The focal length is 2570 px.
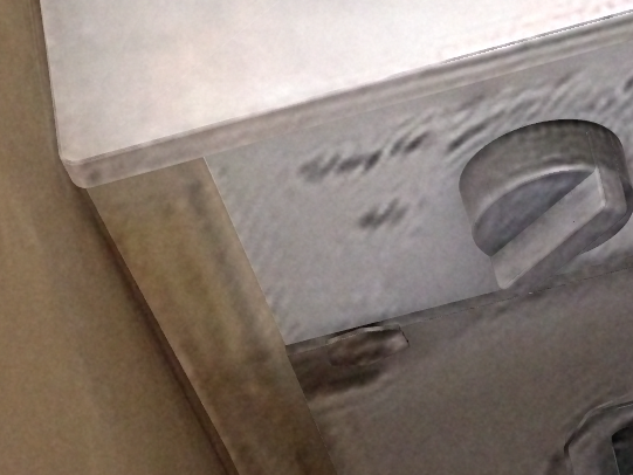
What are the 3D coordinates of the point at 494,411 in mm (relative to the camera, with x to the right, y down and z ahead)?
(47, 46, 675)

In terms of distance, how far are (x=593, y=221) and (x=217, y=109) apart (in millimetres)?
89

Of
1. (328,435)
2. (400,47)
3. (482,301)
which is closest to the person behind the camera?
(400,47)

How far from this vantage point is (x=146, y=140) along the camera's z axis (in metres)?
0.54

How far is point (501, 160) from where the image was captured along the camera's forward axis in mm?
570

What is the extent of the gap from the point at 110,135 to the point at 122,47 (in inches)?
0.88

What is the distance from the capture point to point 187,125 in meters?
0.54

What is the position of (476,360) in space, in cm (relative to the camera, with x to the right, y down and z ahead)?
(4.1, 3.1, 65.1)

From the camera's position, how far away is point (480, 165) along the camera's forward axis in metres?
0.57

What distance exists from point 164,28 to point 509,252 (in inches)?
3.77

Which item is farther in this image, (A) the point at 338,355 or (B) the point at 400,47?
(A) the point at 338,355

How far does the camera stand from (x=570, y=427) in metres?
0.69

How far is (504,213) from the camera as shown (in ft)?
1.88

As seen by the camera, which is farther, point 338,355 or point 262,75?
point 338,355

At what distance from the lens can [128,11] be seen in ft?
1.83

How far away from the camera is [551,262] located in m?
0.58

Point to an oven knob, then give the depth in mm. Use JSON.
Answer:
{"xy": [531, 201], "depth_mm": 571}

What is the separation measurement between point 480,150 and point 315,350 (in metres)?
0.08
